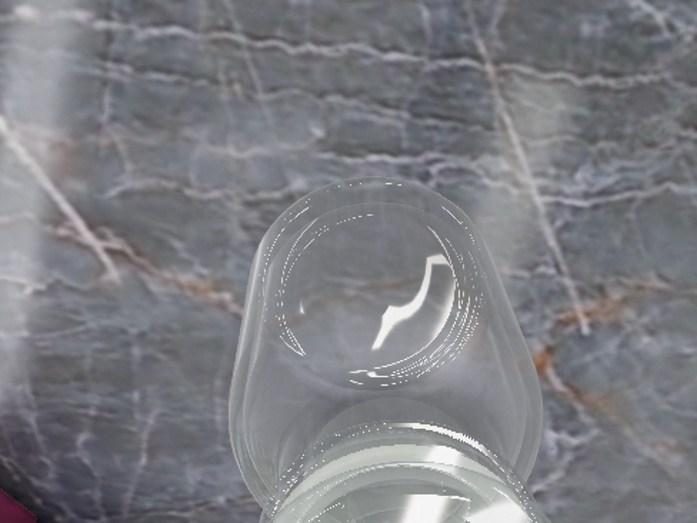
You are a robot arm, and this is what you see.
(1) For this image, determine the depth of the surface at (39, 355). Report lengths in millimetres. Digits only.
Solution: 203
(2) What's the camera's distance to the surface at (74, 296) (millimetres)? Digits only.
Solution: 199
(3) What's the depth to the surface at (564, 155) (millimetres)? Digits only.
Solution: 191
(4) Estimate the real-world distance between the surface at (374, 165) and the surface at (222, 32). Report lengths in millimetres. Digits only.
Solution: 36
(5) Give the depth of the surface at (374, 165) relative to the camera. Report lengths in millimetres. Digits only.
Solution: 190
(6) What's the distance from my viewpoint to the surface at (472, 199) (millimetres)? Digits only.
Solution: 193
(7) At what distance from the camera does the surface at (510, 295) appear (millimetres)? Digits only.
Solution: 201
